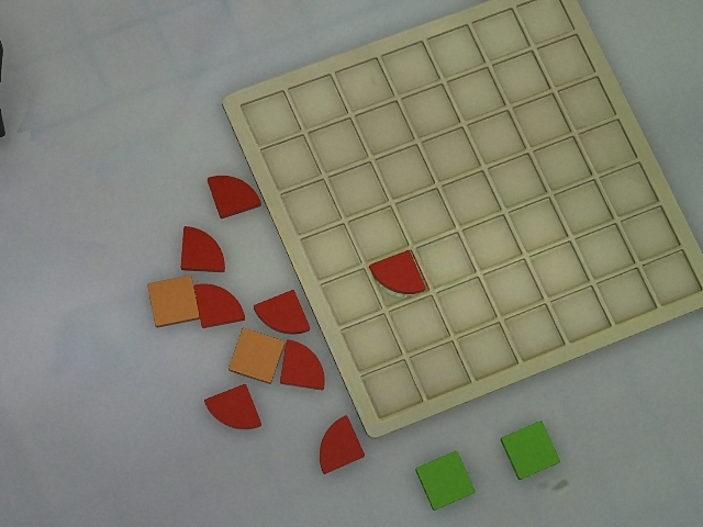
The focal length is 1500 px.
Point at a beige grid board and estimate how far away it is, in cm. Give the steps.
Location: (446, 108)
Opposite edges: (294, 269), (641, 130)
Span in the image = √((641 - 294)² + (269 - 130)²) = 374 px
Real span ≈ 21.7 cm
Depth = focal length · real span / span in the image = 1500 · 21.7 / 374 = 87.0 cm
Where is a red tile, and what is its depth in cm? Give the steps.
Location: (236, 195)
Opposite edges: (228, 175), (241, 212)
Span in the image = √((241 - 228)² + (212 - 175)²) = 39 px
Real span ≈ 2.3 cm
Depth = focal length · real span / span in the image = 1500 · 2.3 / 39 = 88.5 cm
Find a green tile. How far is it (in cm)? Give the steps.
Location: (525, 460)
Opposite edges: (508, 459), (551, 440)
Span in the image = √((551 - 508)² + (459 - 440)²) = 47 px
Real span ≈ 2.6 cm
Depth = focal length · real span / span in the image = 1500 · 2.6 / 47 = 83.0 cm
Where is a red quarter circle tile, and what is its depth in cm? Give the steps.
Location: (402, 269)
Opposite edges: (380, 284), (418, 269)
Span in the image = √((418 - 380)² + (284 - 269)²) = 41 px
Real span ≈ 2.3 cm
Depth = focal length · real span / span in the image = 1500 · 2.3 / 41 = 84.1 cm
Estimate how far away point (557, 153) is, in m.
0.864
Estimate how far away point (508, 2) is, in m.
0.884
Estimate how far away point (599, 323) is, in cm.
84.0
